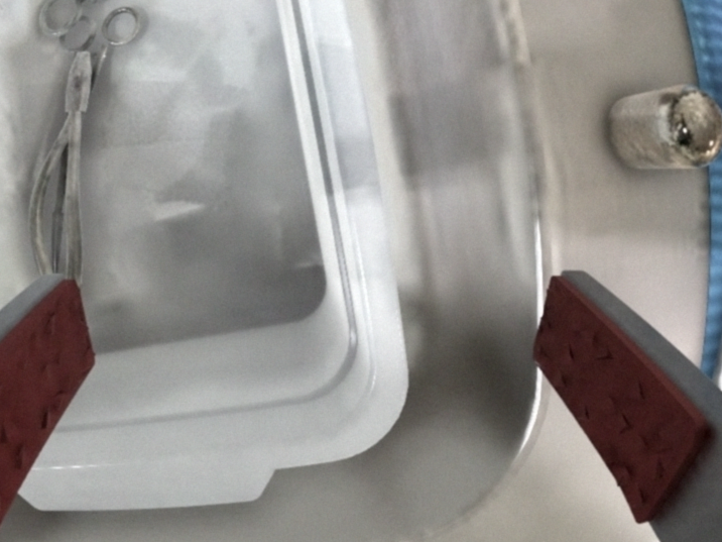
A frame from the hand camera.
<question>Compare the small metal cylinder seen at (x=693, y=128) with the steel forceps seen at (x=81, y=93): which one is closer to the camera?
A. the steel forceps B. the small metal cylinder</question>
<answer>B.</answer>
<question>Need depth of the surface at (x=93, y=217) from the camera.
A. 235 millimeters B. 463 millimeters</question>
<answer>A.</answer>
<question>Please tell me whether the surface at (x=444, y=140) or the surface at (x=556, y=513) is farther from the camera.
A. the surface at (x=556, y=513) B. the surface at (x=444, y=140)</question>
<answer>B.</answer>
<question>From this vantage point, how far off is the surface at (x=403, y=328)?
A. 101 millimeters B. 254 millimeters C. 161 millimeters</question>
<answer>B.</answer>
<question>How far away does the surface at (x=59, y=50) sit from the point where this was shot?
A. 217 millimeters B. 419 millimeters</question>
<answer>A.</answer>
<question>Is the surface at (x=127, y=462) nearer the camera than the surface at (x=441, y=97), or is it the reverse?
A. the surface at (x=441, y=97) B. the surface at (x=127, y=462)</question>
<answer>B.</answer>
